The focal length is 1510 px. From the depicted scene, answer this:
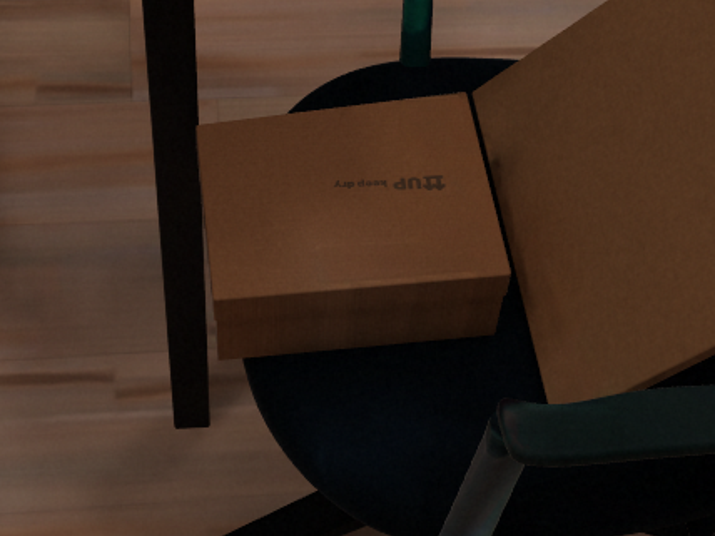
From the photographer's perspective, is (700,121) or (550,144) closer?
(700,121)

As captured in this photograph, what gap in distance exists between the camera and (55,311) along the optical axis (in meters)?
1.766

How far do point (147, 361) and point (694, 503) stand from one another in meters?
0.769

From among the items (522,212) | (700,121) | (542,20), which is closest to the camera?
(700,121)

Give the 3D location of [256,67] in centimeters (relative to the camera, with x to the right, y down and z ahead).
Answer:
(-13.4, -26.6, 201.9)

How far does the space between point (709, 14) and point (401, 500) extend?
448mm

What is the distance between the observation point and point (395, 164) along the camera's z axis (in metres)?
1.198

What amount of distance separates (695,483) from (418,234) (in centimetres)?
28.4

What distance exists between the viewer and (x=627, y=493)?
1.135 meters

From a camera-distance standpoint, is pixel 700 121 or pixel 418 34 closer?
pixel 700 121

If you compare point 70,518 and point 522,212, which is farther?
point 70,518

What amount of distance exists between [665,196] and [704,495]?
23.0 centimetres

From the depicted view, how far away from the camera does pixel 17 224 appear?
1838 millimetres

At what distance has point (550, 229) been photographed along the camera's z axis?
1.227m

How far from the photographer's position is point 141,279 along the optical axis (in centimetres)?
180.0

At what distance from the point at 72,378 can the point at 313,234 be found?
64.8cm

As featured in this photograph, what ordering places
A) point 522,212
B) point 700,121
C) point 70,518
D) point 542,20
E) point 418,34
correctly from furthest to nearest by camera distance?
point 542,20, point 70,518, point 418,34, point 522,212, point 700,121

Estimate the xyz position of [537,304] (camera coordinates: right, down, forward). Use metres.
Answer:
(0.144, 0.029, 1.208)

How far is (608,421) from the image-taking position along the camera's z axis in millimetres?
982

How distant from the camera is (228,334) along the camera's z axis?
115.3 cm

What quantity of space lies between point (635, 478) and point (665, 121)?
0.913 feet

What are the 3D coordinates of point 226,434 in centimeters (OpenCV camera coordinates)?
(-14.5, 18.5, 168.0)

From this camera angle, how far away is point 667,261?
1.128 metres
